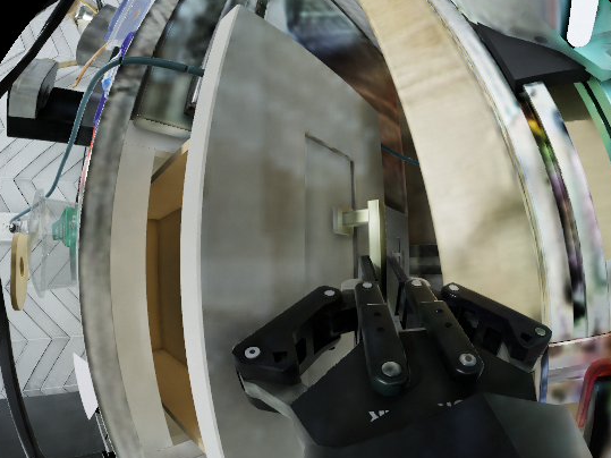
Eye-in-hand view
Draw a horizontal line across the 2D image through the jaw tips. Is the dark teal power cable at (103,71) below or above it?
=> above
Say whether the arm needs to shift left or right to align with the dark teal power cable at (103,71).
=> left
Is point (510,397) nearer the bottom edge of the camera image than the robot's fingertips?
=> yes
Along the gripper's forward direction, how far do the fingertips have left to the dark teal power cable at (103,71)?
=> 5.7 cm
